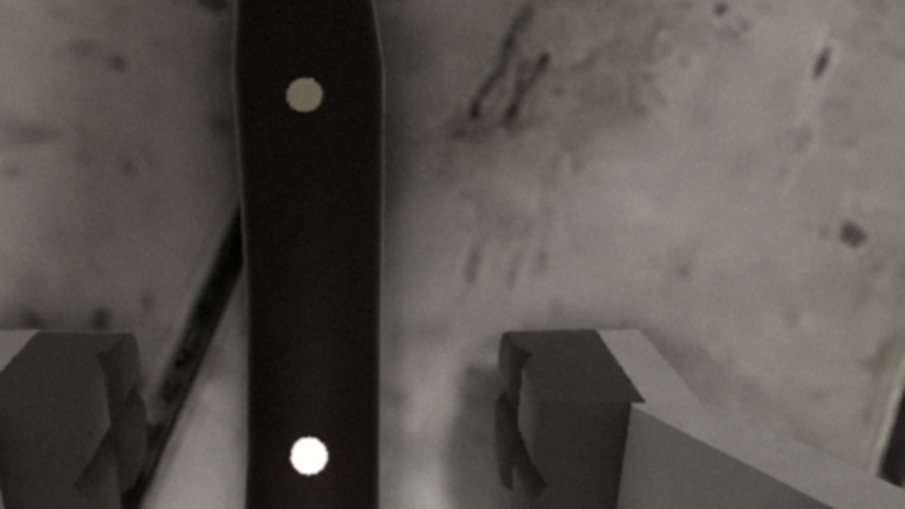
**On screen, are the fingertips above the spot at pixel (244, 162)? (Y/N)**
N

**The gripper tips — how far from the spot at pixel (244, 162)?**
1.1in

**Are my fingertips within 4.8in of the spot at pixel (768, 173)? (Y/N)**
Y

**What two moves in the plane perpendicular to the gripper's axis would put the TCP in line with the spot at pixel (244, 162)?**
left: 0.3in and up: 1.0in

